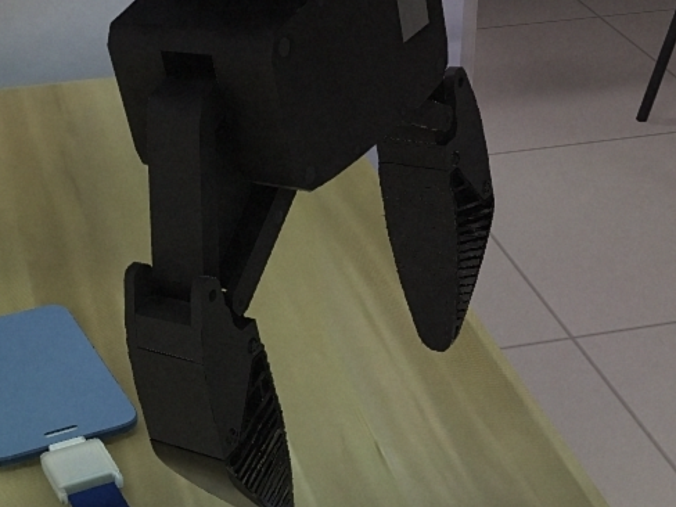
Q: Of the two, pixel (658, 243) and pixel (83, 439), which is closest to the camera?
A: pixel (83, 439)
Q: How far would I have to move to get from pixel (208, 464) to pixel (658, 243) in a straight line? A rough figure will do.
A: roughly 7 ft
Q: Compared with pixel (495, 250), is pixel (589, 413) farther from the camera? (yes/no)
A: no
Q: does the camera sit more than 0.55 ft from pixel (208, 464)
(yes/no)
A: yes
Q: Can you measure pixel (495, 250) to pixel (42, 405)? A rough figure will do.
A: roughly 6 ft
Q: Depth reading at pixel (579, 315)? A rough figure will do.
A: roughly 7 ft
